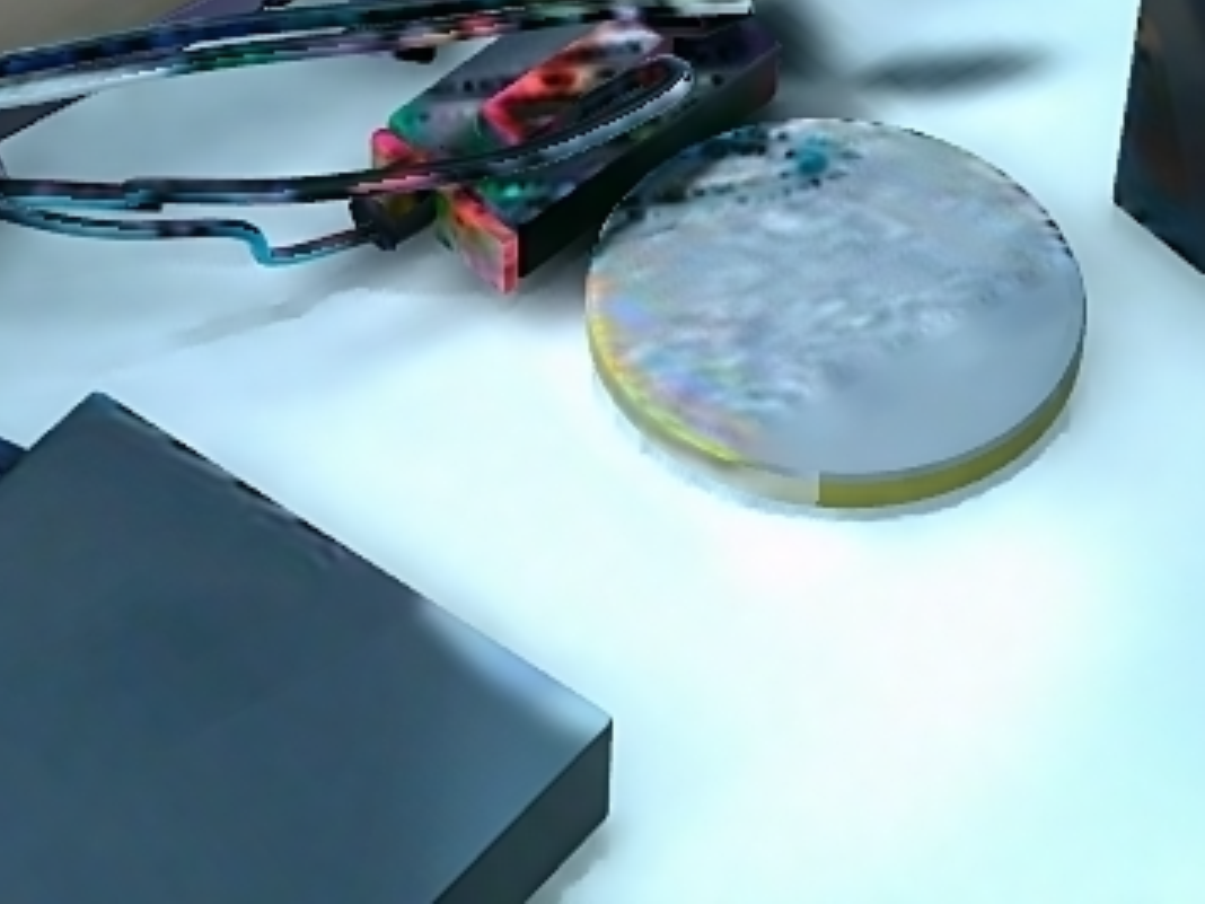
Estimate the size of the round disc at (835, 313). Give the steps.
Physical size ≈ 11.3 cm
Opposite edges: (586, 313), (1086, 313)
Size in pixels = 1086 − 586 = 500 px
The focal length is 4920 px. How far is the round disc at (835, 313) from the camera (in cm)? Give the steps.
Distance = focal length × physical size / size in pixels = 4920 × 11.3 / 500 = 111.2 cm
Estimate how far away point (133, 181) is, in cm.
114.2
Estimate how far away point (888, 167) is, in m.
1.148
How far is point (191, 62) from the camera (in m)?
1.120
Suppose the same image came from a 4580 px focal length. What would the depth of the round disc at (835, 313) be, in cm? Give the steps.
Distance = focal length × physical size / size in pixels = 4580 × 11.3 / 500 = 103.5 cm
